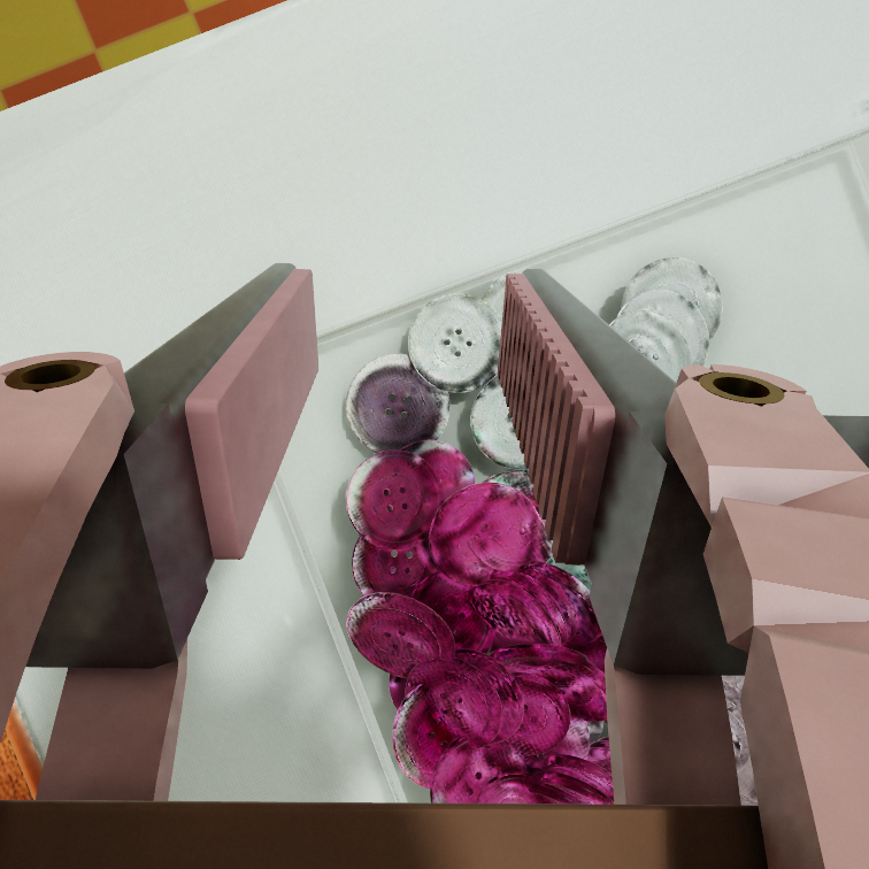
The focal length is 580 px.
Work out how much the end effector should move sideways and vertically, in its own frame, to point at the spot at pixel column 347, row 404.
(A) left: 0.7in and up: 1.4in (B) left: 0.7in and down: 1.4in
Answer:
B
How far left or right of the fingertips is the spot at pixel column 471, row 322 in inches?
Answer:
right: 0.6in
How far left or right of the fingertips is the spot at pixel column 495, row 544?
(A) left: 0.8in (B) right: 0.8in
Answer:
B
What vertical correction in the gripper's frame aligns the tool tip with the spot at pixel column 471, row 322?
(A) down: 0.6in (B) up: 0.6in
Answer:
A
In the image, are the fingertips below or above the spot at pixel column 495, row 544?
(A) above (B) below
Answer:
A
